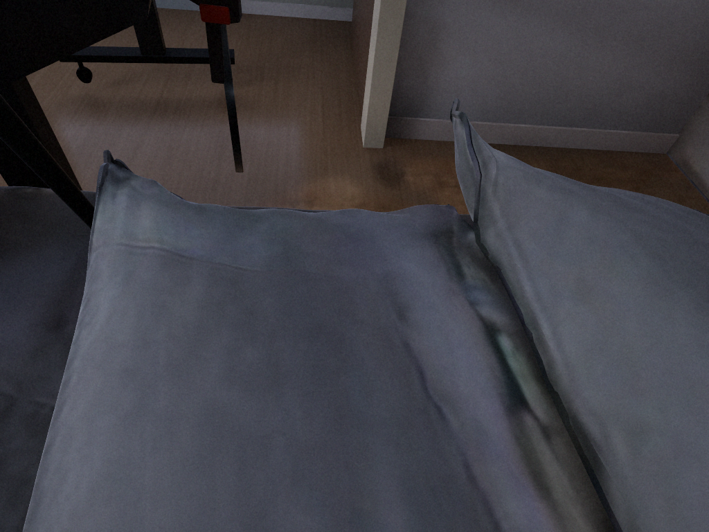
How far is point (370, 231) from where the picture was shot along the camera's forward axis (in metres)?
0.423

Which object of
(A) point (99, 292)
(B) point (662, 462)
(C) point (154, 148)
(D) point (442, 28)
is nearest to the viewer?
(B) point (662, 462)

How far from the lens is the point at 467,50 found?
143.7 centimetres

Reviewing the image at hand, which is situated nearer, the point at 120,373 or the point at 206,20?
the point at 120,373

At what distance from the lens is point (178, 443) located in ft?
0.830

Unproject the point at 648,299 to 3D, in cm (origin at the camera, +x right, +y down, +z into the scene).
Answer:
(17.9, 2.0, 26.8)

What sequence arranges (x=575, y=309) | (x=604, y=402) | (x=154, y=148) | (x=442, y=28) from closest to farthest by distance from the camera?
(x=604, y=402) → (x=575, y=309) → (x=442, y=28) → (x=154, y=148)

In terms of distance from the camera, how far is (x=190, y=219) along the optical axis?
0.412m

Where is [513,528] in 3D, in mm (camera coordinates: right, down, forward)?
(91, 150, 251)

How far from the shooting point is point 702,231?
336 mm

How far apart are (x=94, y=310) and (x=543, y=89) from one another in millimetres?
1633

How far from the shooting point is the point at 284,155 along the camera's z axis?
153.7 cm

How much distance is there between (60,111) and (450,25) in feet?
4.547

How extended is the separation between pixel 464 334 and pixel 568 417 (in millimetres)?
91

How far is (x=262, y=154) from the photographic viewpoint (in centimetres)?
152.8

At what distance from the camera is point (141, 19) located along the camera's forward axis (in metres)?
0.551

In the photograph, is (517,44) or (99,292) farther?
(517,44)

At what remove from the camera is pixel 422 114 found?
1.609 metres

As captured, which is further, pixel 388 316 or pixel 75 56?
pixel 75 56

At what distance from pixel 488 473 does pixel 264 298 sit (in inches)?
7.79

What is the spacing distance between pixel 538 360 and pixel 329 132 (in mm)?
1490

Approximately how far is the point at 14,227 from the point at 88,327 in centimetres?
33.6

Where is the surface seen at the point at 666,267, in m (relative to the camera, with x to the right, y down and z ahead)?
(0.193, 0.001, 0.273)
